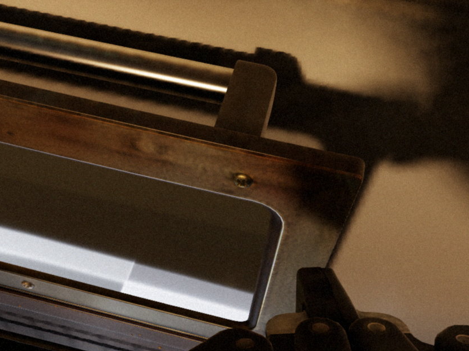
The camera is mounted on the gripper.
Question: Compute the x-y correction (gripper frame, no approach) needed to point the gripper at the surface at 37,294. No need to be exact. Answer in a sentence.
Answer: It's 15 centimeters left and 8 centimeters down in the gripper's frame.

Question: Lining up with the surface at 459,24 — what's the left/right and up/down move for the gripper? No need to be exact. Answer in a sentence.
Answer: Shift it 7 centimeters right and 9 centimeters up.

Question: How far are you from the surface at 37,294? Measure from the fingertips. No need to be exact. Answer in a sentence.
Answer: It measures 25 centimeters.

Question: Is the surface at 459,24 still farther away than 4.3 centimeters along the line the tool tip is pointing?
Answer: yes

